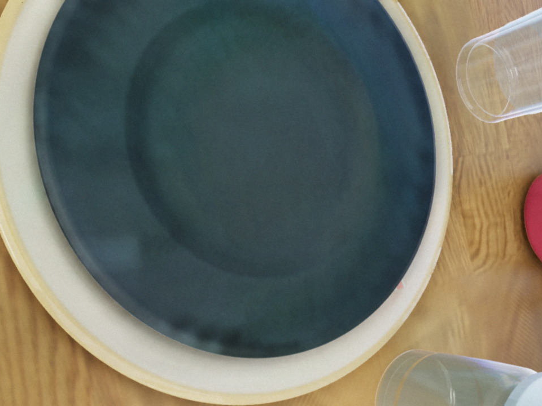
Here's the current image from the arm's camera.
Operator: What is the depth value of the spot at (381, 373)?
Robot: ~31.8 cm
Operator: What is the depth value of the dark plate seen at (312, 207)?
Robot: ~29.1 cm
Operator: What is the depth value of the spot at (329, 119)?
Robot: ~30.1 cm
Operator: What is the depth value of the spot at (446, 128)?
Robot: ~32.7 cm
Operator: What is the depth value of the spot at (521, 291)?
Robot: ~38.6 cm
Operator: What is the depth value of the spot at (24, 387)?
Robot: ~22.7 cm
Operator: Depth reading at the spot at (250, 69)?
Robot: ~28.0 cm
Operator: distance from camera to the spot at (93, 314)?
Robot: ~22.1 cm
